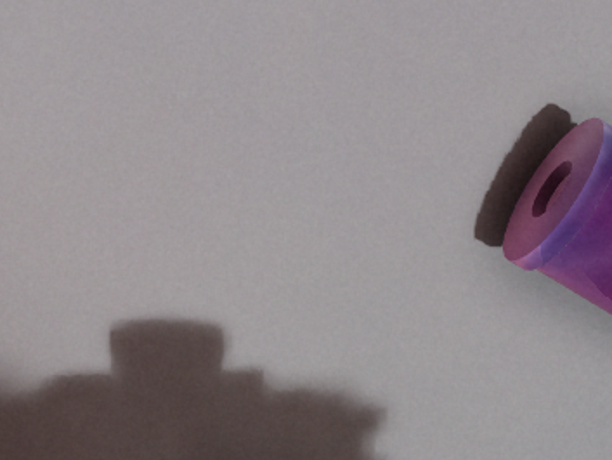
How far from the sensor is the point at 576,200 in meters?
0.166

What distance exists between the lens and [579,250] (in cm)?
17.0

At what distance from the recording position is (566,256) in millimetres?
171

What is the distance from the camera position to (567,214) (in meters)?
0.166

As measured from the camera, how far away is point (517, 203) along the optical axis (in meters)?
0.190

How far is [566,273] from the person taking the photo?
174mm

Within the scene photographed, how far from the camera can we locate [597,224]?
0.168 meters

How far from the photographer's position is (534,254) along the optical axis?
171 millimetres
